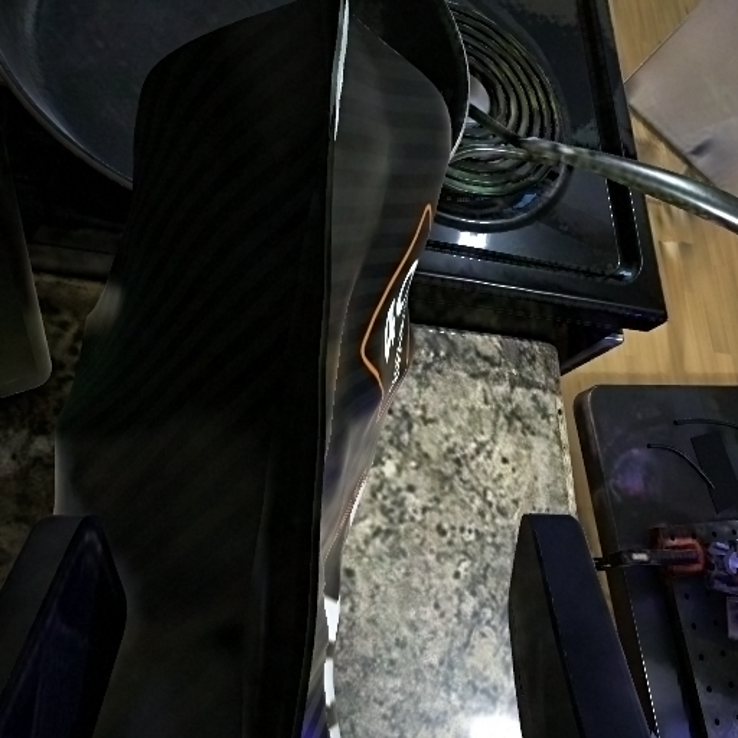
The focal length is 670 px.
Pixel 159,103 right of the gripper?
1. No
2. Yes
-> 1.
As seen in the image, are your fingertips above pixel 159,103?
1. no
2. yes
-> 1.
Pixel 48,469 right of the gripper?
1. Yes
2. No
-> 2.
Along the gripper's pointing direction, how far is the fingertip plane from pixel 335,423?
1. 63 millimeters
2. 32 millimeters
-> 1.
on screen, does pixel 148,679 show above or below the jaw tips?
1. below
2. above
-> 1.
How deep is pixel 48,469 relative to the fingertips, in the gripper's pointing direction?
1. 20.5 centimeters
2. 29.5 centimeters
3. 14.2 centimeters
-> 1.
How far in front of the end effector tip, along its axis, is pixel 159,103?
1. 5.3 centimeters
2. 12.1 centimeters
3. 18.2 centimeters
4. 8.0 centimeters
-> 2.
